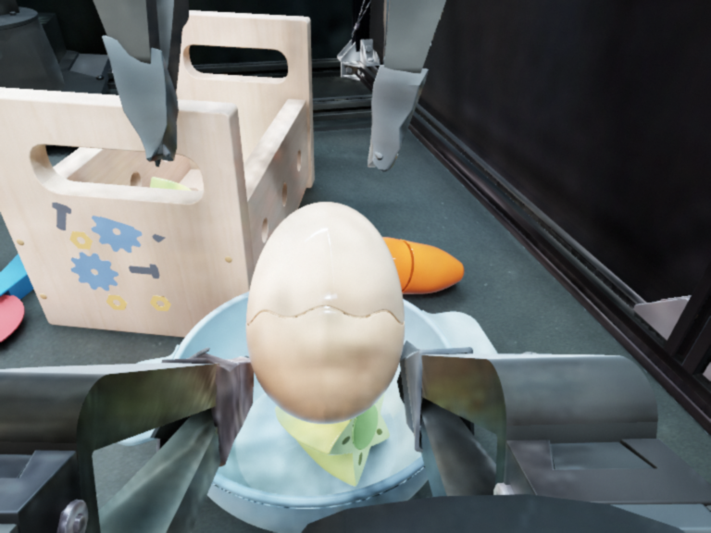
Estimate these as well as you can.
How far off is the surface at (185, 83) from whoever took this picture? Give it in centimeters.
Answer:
Approximately 40.0 cm.
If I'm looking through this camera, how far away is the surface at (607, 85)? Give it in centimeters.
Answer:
Approximately 31.2 cm.
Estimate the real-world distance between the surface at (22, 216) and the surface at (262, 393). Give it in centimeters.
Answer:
Approximately 14.7 cm.
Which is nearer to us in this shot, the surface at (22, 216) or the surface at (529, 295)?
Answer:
The surface at (22, 216).
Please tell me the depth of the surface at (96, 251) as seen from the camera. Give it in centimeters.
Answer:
Approximately 26.2 cm.
